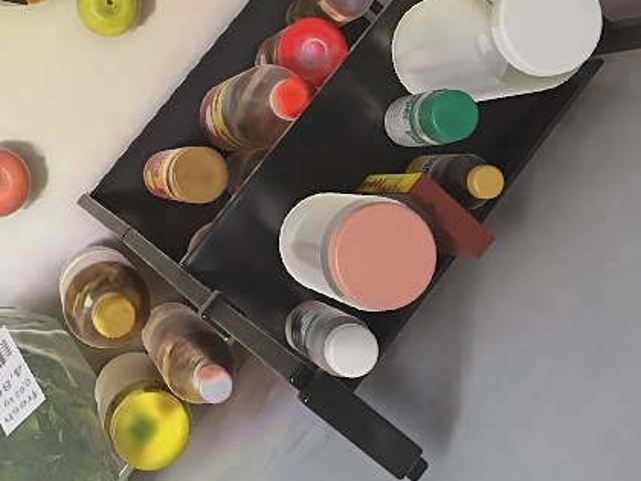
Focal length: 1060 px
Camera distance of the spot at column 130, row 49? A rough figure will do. Roughly 110 centimeters.
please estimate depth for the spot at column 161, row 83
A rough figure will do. The spot at column 161, row 83 sits about 111 centimeters away.
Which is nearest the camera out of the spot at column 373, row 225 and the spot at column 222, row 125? The spot at column 373, row 225 is nearer.
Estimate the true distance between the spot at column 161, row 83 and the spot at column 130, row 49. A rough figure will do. Looks like 5 centimeters.
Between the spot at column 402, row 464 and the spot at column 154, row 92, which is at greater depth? The spot at column 154, row 92 is further.
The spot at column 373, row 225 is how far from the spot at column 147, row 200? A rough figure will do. 49 centimeters
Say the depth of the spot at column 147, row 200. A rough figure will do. It's about 110 centimeters away.
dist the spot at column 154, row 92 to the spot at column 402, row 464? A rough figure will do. Roughly 62 centimeters.
